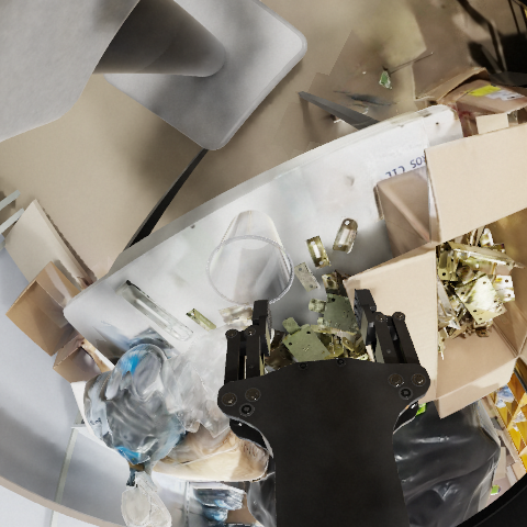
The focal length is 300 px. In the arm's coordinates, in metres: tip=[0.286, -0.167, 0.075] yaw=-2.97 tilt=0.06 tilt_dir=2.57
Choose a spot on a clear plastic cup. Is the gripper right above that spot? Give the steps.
Clear plastic cup: at (242, 258)
Spot straight below the gripper: (292, 211)
Error right in the image ≈ -0.056 m
Error up in the image ≈ -0.035 m
Image right, in the arm's axes = (cos(yaw), sin(yaw)) = (cos(-2.97), sin(-2.97)) = (-0.985, -0.171)
Image up, in the arm's axes = (-sin(yaw), cos(yaw)) = (0.171, -0.985)
Move = error right × image right + error up × image up = -0.056 × (-0.985, -0.171) + (-0.035) × (0.171, -0.985) = (0.049, 0.044) m
New position = tip + move = (0.286, -0.167) + (0.049, 0.044) = (0.335, -0.123) m
Length of the move = √(0.049² + 0.044²) = 0.066 m
Lined up (within 0.02 m)? 0.066 ≥ 0.02, so no
